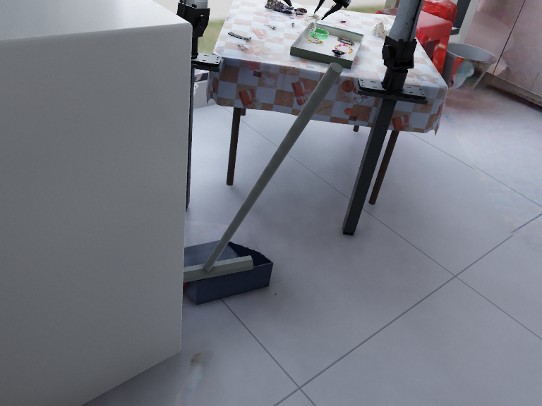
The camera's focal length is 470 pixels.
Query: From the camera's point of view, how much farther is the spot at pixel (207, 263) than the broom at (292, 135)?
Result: 1.4 ft
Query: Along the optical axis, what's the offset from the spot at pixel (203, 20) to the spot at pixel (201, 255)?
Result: 0.7 ft
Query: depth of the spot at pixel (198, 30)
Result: 4.4 ft
